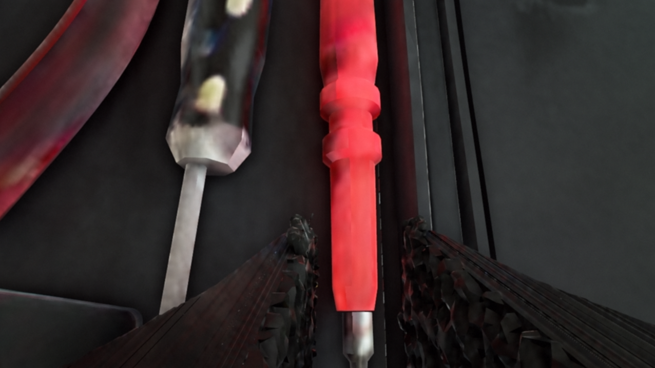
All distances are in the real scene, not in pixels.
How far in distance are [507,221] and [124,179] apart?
10.1cm

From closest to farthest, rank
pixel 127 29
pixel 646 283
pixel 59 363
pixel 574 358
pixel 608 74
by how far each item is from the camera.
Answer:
pixel 574 358 < pixel 59 363 < pixel 127 29 < pixel 646 283 < pixel 608 74

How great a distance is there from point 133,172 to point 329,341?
0.063 meters

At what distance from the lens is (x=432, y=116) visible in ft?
0.383

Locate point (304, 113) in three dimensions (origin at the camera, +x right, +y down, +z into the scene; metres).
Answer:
(-0.006, -0.019, 0.117)

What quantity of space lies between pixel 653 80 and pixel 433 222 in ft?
0.335

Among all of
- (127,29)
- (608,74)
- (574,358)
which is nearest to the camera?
(574,358)

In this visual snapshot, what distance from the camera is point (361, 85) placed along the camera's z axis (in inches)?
4.16

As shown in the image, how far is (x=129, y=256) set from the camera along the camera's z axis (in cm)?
10.0

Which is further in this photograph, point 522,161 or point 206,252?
point 522,161

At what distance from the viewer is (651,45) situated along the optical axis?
0.492ft

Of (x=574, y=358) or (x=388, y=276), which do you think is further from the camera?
(x=388, y=276)

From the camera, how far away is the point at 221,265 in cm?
10.3

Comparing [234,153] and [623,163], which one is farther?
[623,163]

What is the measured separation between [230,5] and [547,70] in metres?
0.101

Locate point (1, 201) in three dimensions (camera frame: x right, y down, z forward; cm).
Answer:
(-6.6, 0.3, 8.7)

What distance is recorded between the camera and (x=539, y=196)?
123 mm

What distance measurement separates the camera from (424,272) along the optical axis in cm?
6.5

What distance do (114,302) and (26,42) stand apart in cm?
6.9

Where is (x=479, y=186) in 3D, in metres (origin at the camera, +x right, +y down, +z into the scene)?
(0.039, 0.001, 0.111)

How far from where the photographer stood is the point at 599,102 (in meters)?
0.138

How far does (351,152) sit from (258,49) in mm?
34

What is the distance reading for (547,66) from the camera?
5.45 inches
